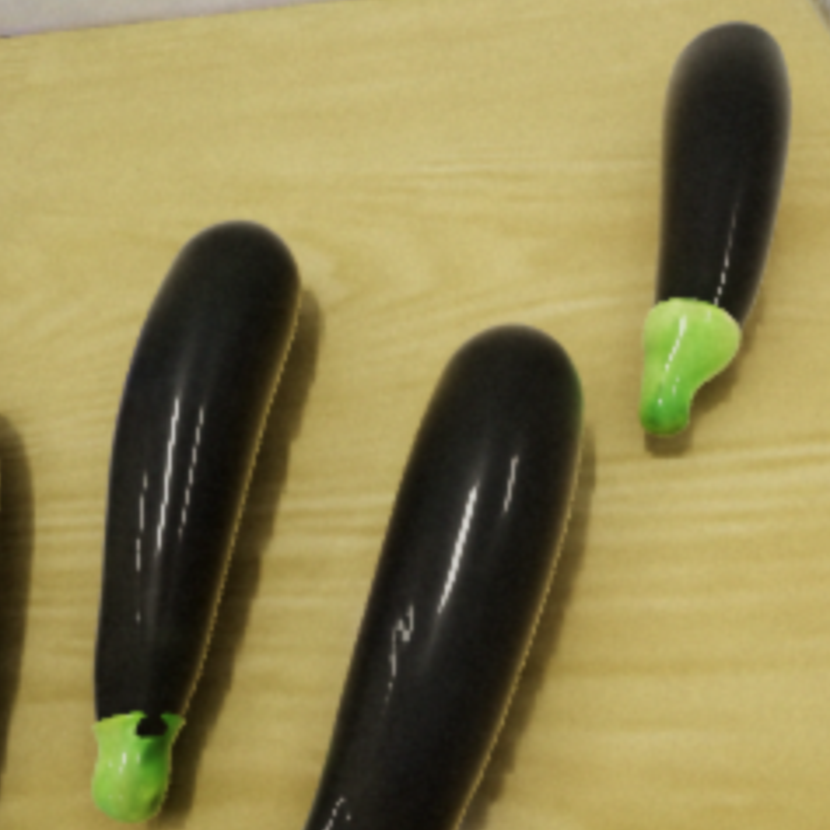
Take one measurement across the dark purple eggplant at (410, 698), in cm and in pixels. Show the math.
Real size ≈ 3.3 cm
Edges: (343, 679), (500, 725)
Size in pixels = sqrt((500 - 343)^2 + (725 - 679)^2) = 164 px
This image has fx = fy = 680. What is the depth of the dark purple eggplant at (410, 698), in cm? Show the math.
Distance = focal length * real size / size in pixels = 680 * 3.3 / 164 = 13.7 cm
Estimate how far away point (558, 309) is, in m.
0.223
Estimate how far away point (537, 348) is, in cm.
16.8
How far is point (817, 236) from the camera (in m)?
0.227
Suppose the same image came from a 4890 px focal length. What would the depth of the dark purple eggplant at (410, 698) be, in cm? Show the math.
Distance = focal length * real size / size in pixels = 4890 * 3.3 / 164 = 98.4 cm
